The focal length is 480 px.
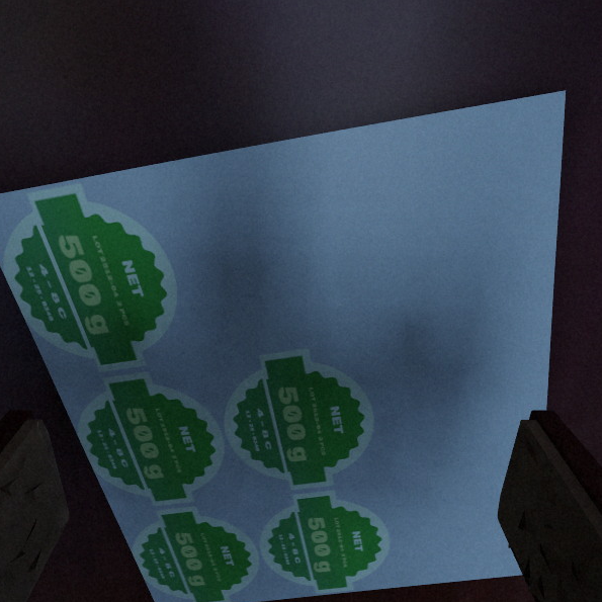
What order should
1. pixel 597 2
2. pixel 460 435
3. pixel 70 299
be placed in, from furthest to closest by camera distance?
pixel 460 435
pixel 70 299
pixel 597 2

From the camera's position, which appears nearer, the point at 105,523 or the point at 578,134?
the point at 578,134

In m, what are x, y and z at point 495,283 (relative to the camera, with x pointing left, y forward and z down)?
(-0.057, 0.139, -0.005)

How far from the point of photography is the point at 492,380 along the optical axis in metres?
0.153

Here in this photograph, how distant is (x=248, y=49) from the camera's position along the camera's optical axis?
11.6cm

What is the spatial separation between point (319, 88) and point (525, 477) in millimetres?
97

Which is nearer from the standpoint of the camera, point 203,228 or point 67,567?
point 203,228

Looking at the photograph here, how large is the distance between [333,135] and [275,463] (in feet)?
0.367

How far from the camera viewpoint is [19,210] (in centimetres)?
13.1

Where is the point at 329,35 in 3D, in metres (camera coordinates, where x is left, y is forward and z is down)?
(-0.007, 0.114, -0.064)

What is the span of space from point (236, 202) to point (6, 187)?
0.208ft

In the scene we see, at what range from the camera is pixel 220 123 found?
123 millimetres

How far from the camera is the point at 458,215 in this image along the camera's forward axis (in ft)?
0.428

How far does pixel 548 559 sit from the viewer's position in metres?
0.067

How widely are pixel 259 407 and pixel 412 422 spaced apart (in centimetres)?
5.2

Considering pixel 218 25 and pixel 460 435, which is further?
pixel 460 435

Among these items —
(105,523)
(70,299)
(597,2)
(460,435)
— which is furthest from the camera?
(105,523)

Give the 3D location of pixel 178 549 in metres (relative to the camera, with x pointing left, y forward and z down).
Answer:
(0.048, 0.188, 0.098)

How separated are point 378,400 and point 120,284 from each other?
8.9 centimetres

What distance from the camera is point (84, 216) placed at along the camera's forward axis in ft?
0.430

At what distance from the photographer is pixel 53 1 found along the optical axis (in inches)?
4.39

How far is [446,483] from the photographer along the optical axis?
0.172 metres

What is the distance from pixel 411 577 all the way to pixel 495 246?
0.141 metres
